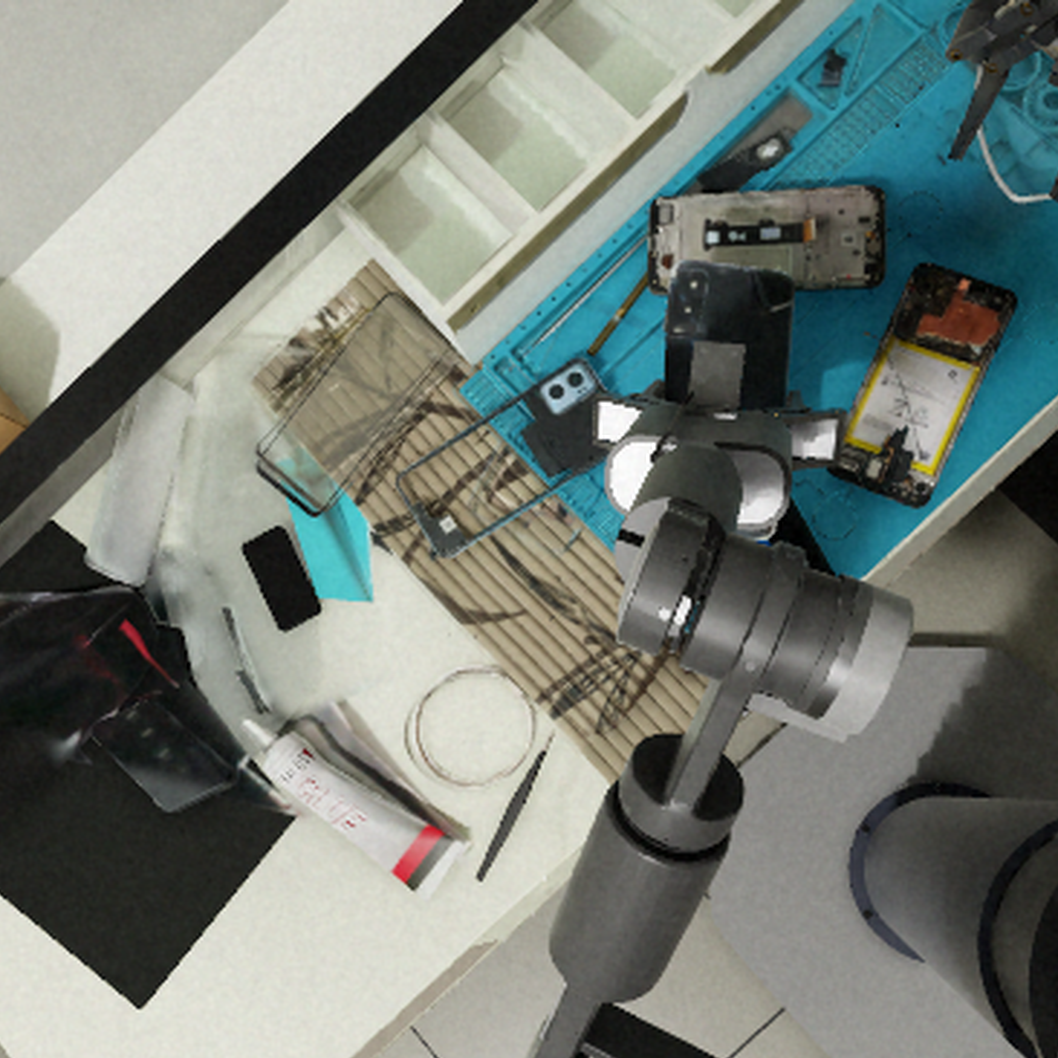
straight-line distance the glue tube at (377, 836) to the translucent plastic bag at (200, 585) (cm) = 23.3
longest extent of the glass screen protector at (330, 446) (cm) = 16.7
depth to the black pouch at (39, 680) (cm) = 90.1
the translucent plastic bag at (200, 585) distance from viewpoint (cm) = 90.9
